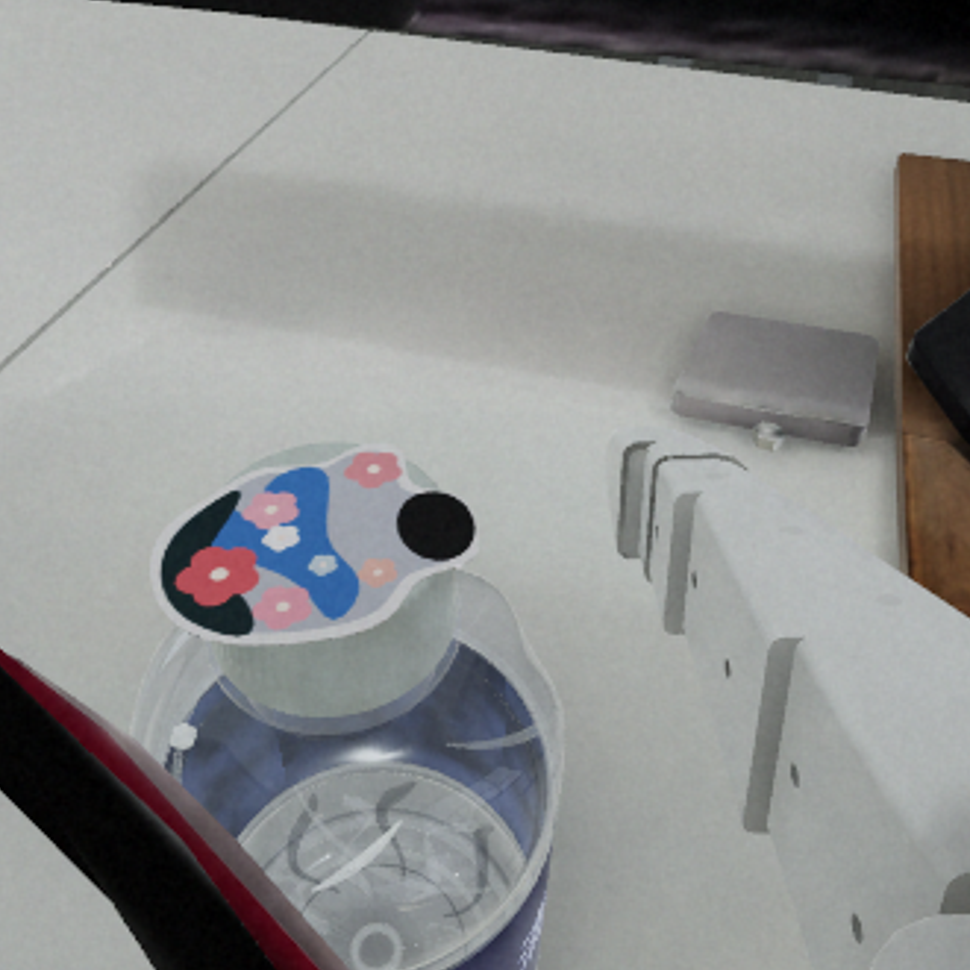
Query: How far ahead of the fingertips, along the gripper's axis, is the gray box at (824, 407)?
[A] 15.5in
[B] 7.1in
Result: [B]
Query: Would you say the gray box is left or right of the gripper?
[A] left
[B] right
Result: [B]
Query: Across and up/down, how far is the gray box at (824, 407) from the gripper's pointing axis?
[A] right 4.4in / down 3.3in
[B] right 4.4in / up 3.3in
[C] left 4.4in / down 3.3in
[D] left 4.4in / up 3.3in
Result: [A]
